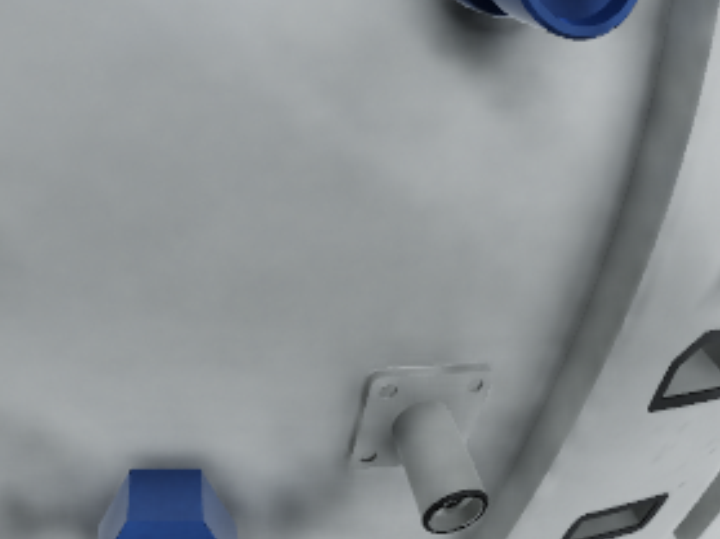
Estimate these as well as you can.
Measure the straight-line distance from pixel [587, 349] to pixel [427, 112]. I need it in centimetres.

3.9 centimetres

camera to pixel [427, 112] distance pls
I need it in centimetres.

5.9 centimetres

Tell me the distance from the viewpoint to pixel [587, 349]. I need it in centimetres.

7.8 centimetres

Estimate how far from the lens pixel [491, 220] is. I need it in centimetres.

6.8 centimetres

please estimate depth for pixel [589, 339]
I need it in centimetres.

7.7 centimetres

